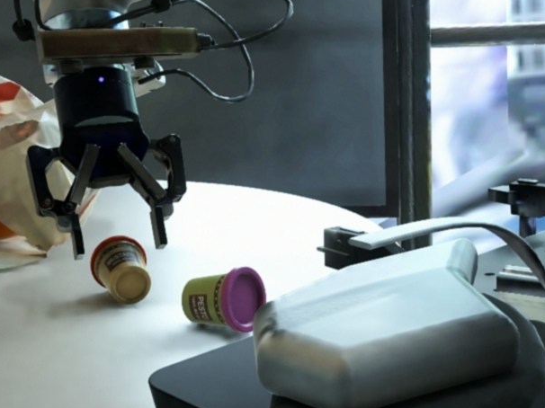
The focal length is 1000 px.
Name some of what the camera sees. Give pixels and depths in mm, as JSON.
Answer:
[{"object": "beige cup", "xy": [125, 259], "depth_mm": 885}, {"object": "green container", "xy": [197, 306], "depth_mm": 802}]

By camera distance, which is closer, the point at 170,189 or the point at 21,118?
the point at 170,189

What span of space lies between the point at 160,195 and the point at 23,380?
0.243 m

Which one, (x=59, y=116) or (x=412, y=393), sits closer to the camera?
(x=412, y=393)

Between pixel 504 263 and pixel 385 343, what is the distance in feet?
1.310

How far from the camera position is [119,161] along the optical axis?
91.7 cm

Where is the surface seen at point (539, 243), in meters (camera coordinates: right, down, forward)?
(0.218, 0.033, 0.810)

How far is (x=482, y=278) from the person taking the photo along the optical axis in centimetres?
69.1

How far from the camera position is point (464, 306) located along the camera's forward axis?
0.376 metres

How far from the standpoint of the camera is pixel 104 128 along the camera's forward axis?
3.026 ft

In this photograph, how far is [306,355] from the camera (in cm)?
34.4

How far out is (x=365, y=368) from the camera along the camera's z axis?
0.336 m

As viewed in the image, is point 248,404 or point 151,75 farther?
point 151,75

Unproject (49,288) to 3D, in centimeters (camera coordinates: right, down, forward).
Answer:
(-21.1, 8.0, 95.1)

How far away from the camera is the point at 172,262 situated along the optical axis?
1.021 metres

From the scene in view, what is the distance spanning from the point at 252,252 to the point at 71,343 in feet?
0.977

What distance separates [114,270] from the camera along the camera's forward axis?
877mm

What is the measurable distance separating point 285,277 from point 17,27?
1.091ft
